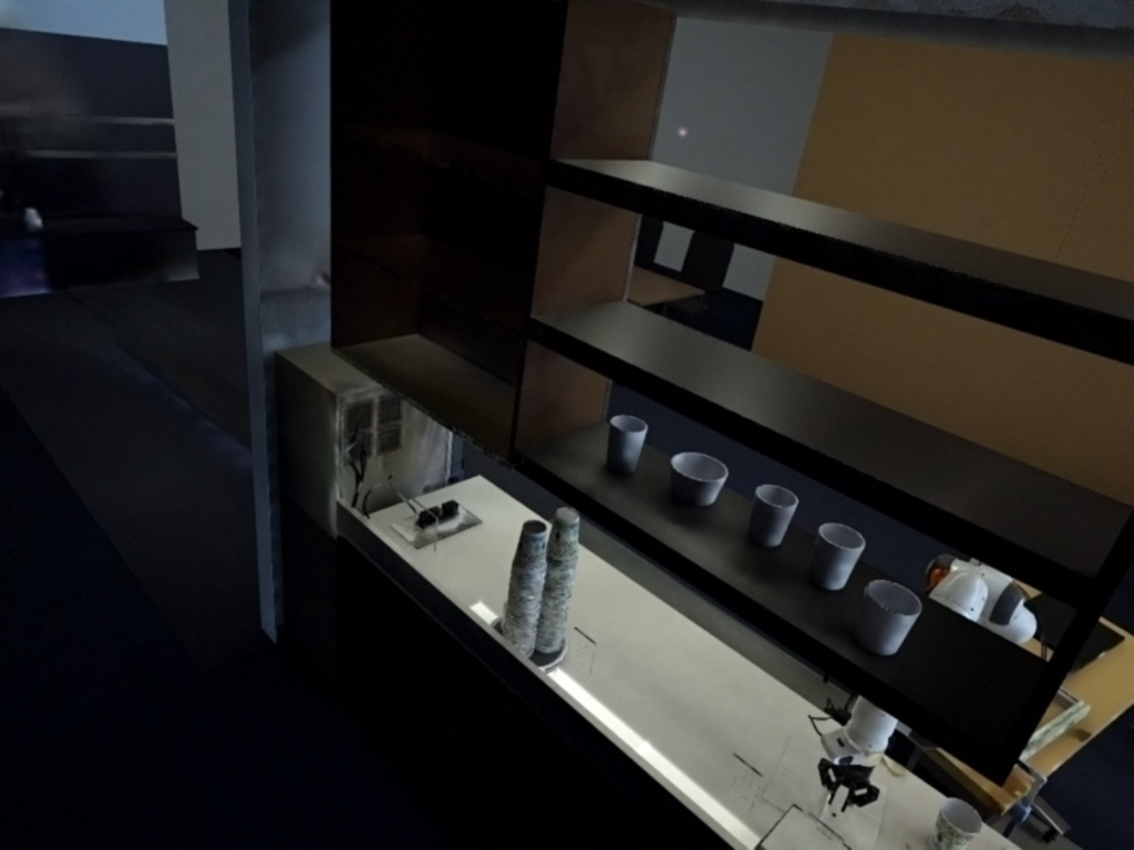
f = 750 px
the cup near (844, 551) longest dimension:
0.12 m
depth of the paper coffee cup near (965, 825):
1.69 m
depth reading for the cup near (844, 551):
1.36 m
